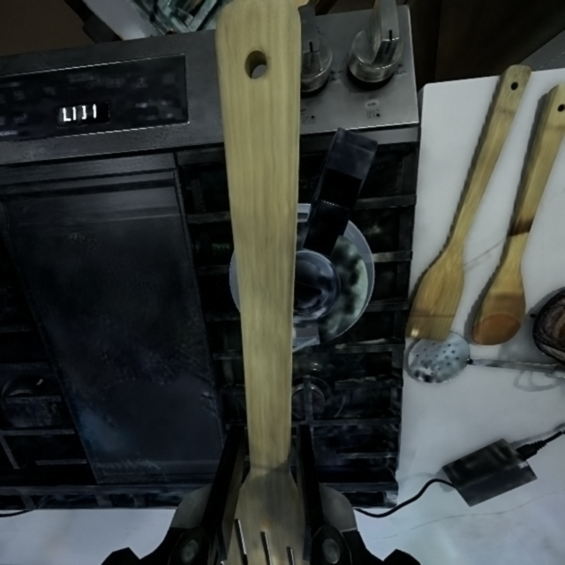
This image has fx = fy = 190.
Question: Which is further off, the griddle plate near (131, 249) or the wooden spatula near (267, 339)?
Options: the wooden spatula | the griddle plate
Answer: the griddle plate

Question: Which lies at a shorter distance from the camera: pixel (101, 525) or pixel (500, 192)?
Options: pixel (101, 525) | pixel (500, 192)
Answer: pixel (500, 192)

Question: the depth at pixel (471, 106)?
Options: 963 mm | 213 mm | 453 mm | 2046 mm
Answer: 213 mm

Question: For this image, is the black stovetop near (395, 344) less than 500 mm away from the camera?
Options: Yes | No
Answer: Yes

